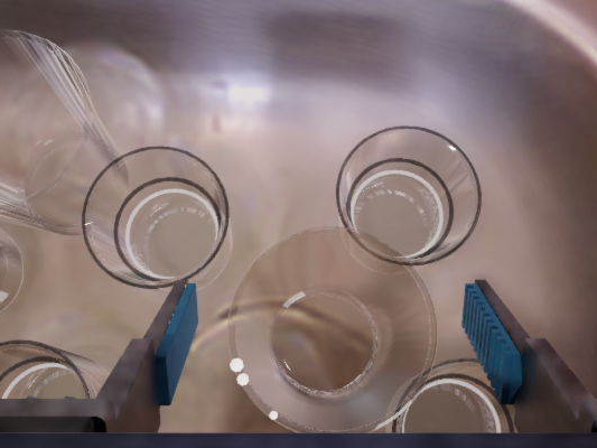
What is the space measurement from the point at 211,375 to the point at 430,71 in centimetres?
17.9

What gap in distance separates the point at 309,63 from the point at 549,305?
16.4 centimetres

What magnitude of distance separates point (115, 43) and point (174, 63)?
0.030 m

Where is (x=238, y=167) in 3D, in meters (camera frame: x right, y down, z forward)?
(-0.030, -0.028, 0.314)

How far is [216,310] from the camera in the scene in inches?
11.73

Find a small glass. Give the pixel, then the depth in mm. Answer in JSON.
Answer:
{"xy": [171, 218], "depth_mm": 299}

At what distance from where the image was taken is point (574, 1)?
0.256 metres

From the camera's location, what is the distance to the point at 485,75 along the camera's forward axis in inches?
11.45

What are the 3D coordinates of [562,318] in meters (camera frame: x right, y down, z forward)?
(0.121, 0.043, 0.287)

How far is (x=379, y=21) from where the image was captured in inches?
11.36

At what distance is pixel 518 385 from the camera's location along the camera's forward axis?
169 mm

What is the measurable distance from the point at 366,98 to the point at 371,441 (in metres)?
0.230

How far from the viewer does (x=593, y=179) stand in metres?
0.267

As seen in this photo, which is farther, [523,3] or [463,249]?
[463,249]

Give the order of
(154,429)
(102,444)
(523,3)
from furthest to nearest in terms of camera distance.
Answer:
1. (523,3)
2. (154,429)
3. (102,444)

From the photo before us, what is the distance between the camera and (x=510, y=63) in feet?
0.909

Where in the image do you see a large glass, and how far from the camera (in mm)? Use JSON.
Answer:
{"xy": [342, 328], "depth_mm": 287}

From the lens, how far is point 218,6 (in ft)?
0.957

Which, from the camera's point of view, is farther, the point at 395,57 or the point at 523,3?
the point at 395,57
